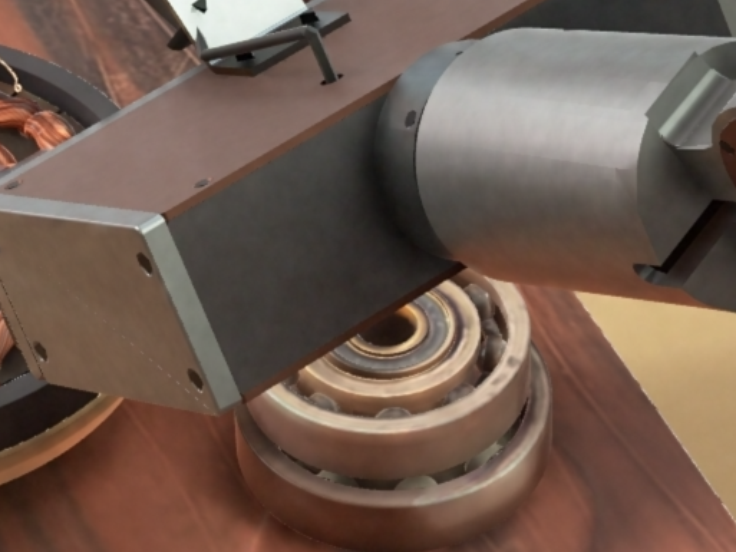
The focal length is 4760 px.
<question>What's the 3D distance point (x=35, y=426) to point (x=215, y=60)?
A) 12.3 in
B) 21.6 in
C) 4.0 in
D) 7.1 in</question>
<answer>D</answer>
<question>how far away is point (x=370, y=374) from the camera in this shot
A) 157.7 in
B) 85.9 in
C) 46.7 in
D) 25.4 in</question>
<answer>C</answer>
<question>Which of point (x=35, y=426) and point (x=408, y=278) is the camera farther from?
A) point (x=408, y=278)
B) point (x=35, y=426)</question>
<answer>B</answer>
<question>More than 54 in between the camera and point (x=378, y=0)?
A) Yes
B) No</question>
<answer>B</answer>
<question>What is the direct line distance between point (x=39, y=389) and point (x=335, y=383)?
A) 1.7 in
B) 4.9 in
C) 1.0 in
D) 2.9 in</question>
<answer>D</answer>
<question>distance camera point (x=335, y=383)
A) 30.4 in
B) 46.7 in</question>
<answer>B</answer>
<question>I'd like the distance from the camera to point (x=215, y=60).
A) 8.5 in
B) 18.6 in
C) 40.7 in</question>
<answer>C</answer>
